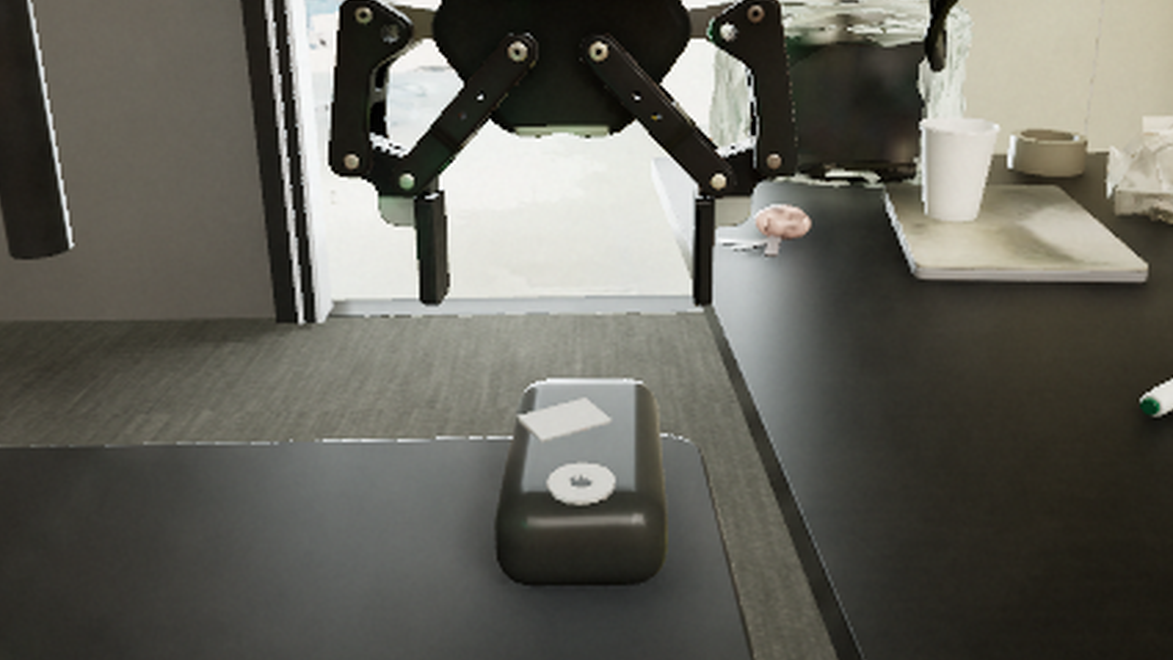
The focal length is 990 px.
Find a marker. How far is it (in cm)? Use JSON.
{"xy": [1163, 401], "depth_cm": 68.1}
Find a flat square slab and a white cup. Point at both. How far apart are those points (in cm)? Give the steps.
Flat square slab: at (1014, 236), depth ≈ 102.9 cm
White cup: at (956, 189), depth ≈ 106.2 cm
Offset in the image plane ≈ 7.0 cm
Depth offset = 106.2 − 102.9 = 3.3 cm
Straight-line distance = √(offset in the image plane² + depth offset²) = √(7.0² + 3.3²) = 7.7 cm
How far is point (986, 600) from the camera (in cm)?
50.3
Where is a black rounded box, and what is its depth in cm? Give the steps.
Position in the image: (589, 454)
Opposite edges: (502, 483), (665, 483)
Size in the image = 665 − 502 = 163 px
True size ≈ 5.4 cm
Distance from the camera = focal length × true size / size in the image = 990 × 5.4 / 163 = 32.8 cm
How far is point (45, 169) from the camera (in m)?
0.620
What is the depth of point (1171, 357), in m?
0.783
